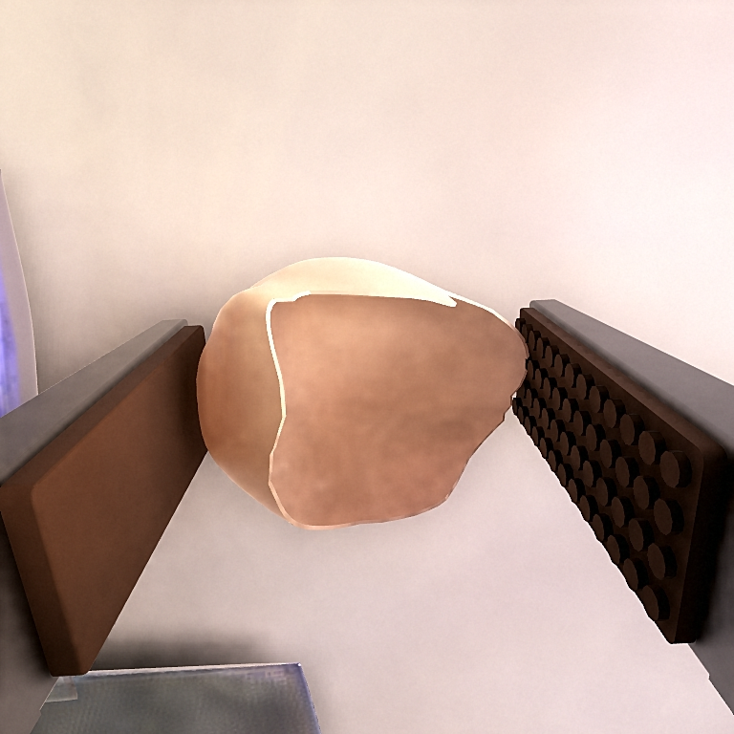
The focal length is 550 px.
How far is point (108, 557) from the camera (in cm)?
5.7
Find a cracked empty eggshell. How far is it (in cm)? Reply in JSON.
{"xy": [320, 353], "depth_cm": 10.9}
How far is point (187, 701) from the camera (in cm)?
12.6
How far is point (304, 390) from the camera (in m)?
0.110
